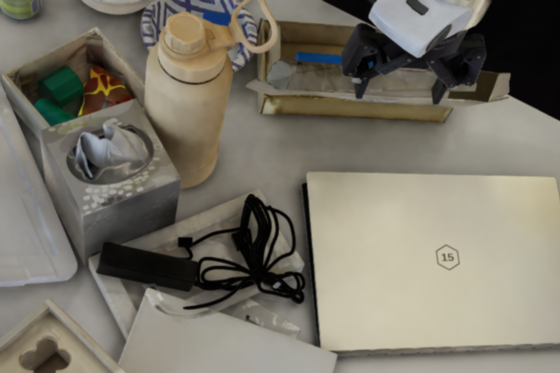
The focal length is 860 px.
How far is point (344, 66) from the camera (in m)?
0.922
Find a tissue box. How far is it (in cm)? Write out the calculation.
Location: (108, 198)
Edge pixels: (80, 116), (140, 237)
Size in the image = √((140 − 80)² + (237 − 116)²) = 135 px
Physical size ≈ 15.1 cm
Distance = focal length × physical size ÷ size in the image = 860 × 15.1 ÷ 135 = 96.2 cm
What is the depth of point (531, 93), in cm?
227.0
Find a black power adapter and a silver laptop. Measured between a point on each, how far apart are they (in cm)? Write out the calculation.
Black power adapter: pixel (139, 259), depth ≈ 94.4 cm
Silver laptop: pixel (514, 266), depth ≈ 108.8 cm
Difference in the image plane ≈ 43.8 cm
Depth difference = 108.8 − 94.4 = 14.4 cm
Total distance = √(difference in the image plane² + depth difference²) = √(43.8² + 14.4²) = 46.1 cm
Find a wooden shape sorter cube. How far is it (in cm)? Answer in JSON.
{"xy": [48, 305], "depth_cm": 81.1}
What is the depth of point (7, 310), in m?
0.940
